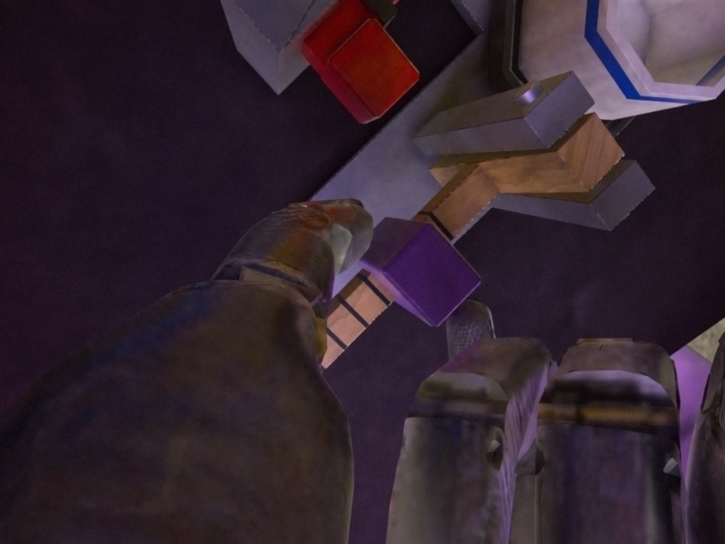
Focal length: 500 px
Input: Which is farther from the spot the photo was taken from, the spot at pixel 653,24 or the spot at pixel 126,338? Reply in plain English.
Output: The spot at pixel 653,24 is more distant.
Input: What distance is the spot at pixel 459,76 from the camera at? Reply in plain English.
Output: 216 millimetres, roughly.
Input: If you measured from the camera, would the spot at pixel 404,148 or the spot at pixel 693,140 be closer? Reply in plain English.
Output: Pretty sure it's the spot at pixel 404,148.
Input: Estimate depth: the spot at pixel 608,111. Reply in plain English.
Output: I'd say 192 millimetres.
Input: How far from the camera would you say the spot at pixel 129,114 is? Reply in plain English.
Output: The camera is 206 millimetres from the spot at pixel 129,114.
Input: How far is the spot at pixel 693,140 away from the spot at pixel 608,111? Reply in plain English.
Output: 93 millimetres or so.
